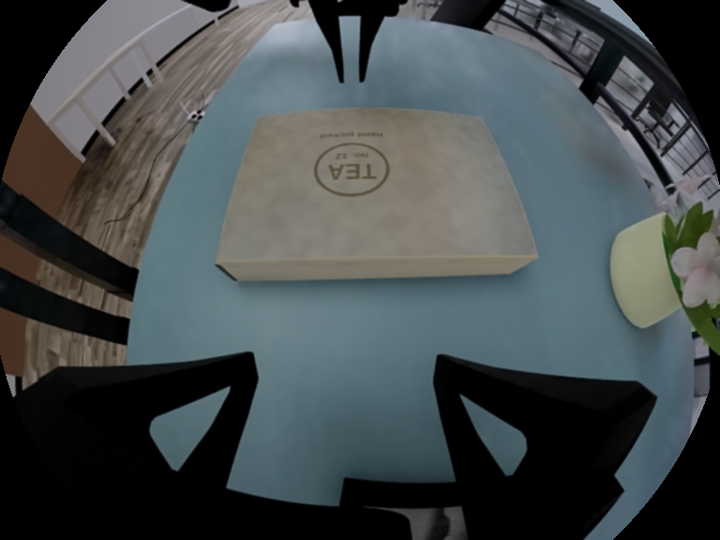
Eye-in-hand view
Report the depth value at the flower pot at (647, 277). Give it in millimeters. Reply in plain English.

The flower pot at (647, 277) sits about 133 mm away.

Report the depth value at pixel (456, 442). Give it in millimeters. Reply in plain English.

Pixel (456, 442) sits about 65 mm away.

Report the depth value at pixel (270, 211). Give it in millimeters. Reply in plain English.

Pixel (270, 211) sits about 161 mm away.

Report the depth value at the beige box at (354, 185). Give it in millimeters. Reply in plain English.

The beige box at (354, 185) sits about 167 mm away.

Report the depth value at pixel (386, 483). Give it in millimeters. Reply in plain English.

Pixel (386, 483) sits about 130 mm away.

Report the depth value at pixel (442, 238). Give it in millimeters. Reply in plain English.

Pixel (442, 238) sits about 153 mm away.

